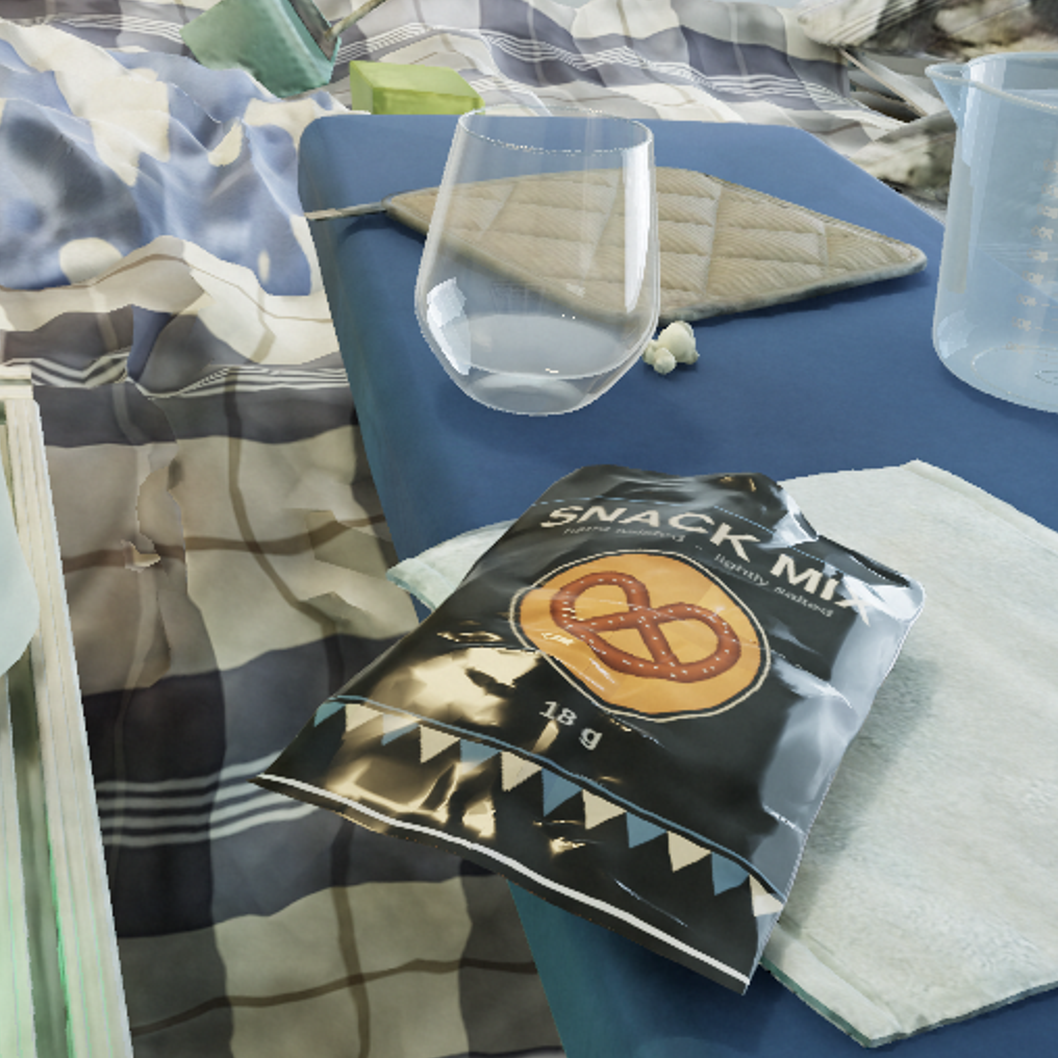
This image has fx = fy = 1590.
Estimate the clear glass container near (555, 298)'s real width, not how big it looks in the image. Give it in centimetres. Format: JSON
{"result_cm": 8.6}
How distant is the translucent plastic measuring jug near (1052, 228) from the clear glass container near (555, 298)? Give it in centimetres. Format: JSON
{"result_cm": 19.3}
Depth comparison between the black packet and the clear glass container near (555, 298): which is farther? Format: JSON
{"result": "clear glass container"}
